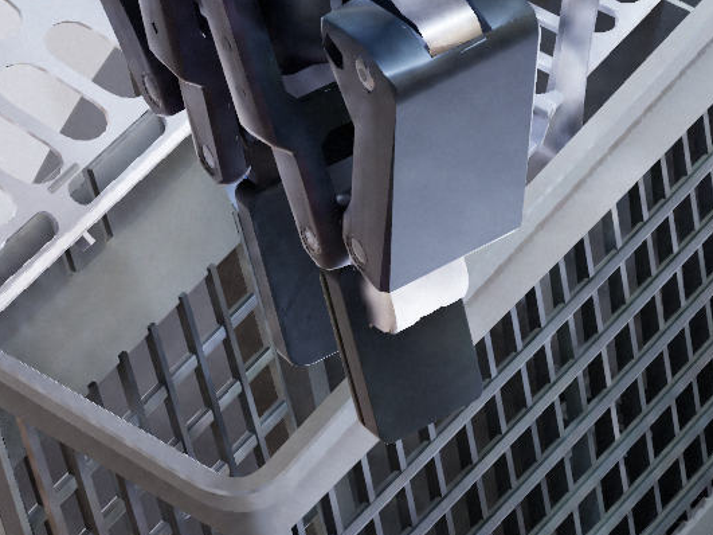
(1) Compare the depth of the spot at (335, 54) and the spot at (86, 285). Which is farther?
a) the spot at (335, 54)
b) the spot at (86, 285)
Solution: b
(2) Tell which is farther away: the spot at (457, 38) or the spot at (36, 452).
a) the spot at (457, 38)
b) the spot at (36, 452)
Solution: b
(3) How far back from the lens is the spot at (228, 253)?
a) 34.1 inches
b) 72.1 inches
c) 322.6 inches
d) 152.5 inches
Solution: a
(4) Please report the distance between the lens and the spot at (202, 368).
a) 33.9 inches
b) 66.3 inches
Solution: a
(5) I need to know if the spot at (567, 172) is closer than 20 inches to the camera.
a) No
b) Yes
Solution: a
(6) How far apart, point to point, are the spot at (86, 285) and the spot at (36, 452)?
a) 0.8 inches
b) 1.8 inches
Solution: b
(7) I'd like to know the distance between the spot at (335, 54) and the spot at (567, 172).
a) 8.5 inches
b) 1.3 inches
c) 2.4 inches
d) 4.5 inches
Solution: a
